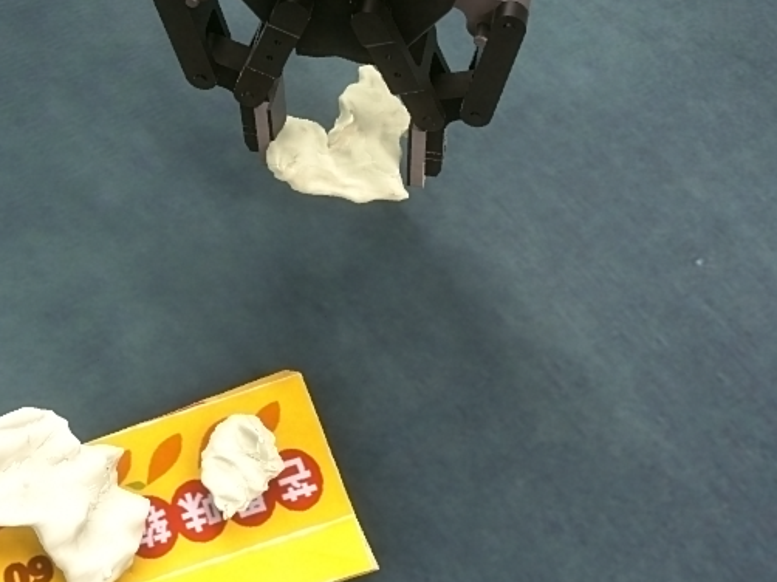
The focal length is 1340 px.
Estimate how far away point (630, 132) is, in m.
0.62
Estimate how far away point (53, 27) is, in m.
0.65
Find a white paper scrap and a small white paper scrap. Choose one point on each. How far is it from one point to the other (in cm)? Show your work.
White paper scrap: at (361, 124), depth ≈ 54.8 cm
Small white paper scrap: at (225, 463), depth ≈ 47.6 cm
Offset across the image ≈ 13.8 cm
Depth offset = 54.8 - 47.6 = 7.2 cm
Straight-line distance = sqrt(offset across the image^2 + depth offset^2) = sqrt(13.8^2 + 7.2^2) = 15.6 cm
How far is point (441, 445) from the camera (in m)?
0.53
